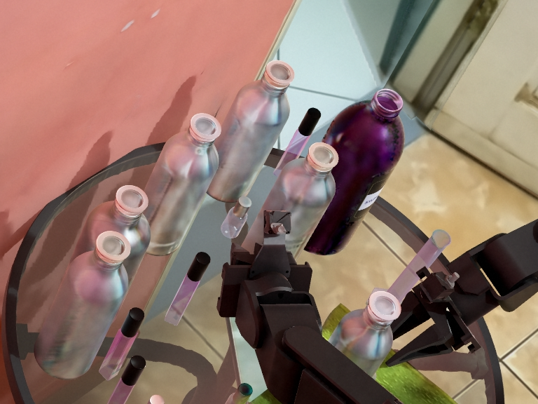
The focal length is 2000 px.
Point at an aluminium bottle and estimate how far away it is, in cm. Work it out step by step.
Position in the image: (72, 334)
Opposite edges: (53, 301), (109, 328)
Size in the image = √((109 - 53)² + (328 - 301)²) = 62 px
True size ≈ 6.7 cm
Depth = focal length · true size / size in the image = 2000 · 6.7 / 62 = 216.1 cm
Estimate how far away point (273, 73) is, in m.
2.323
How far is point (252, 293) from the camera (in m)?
2.197
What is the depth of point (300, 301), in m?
2.218
